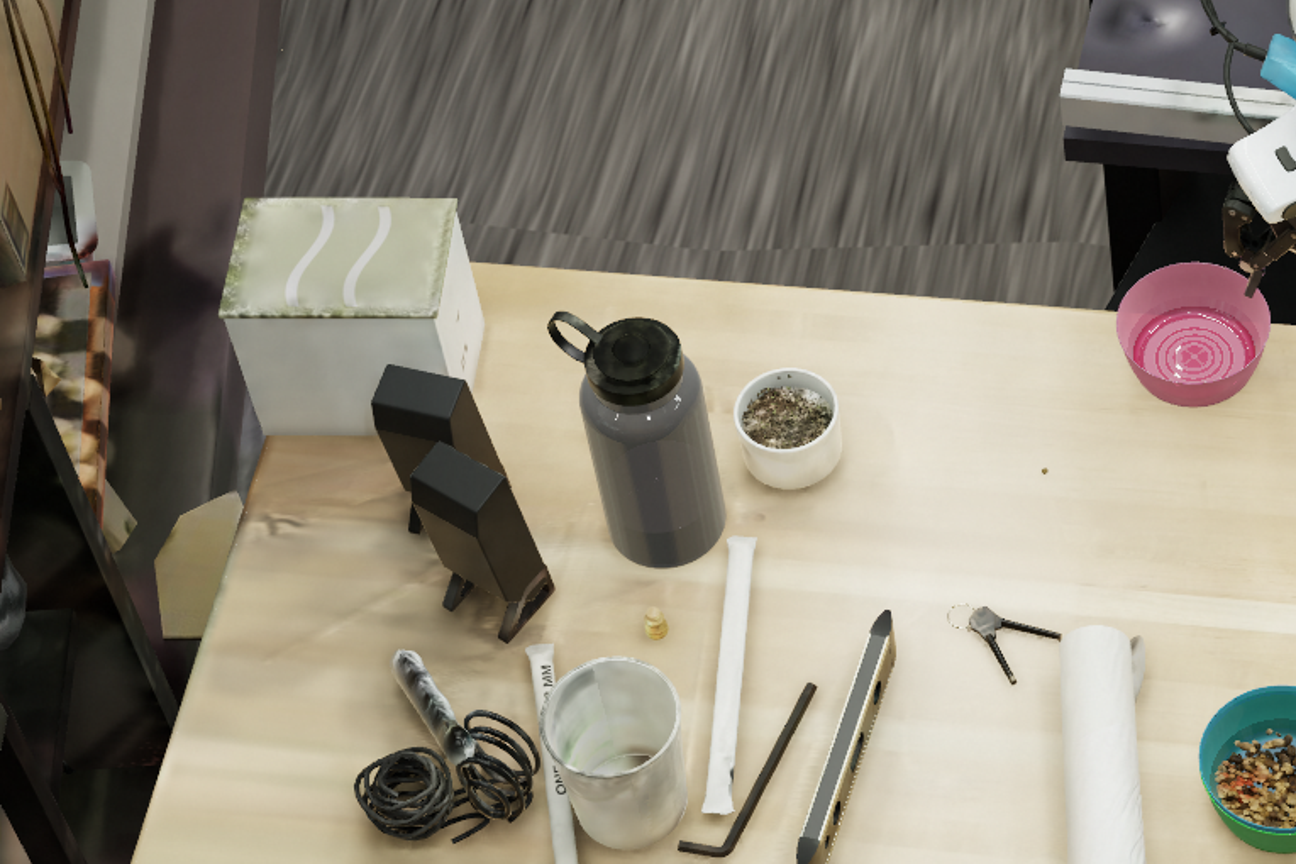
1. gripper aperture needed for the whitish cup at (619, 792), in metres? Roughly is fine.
0.1 meters
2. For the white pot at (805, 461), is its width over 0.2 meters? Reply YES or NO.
NO
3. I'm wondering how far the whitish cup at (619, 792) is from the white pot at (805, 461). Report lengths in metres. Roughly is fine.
0.3 meters
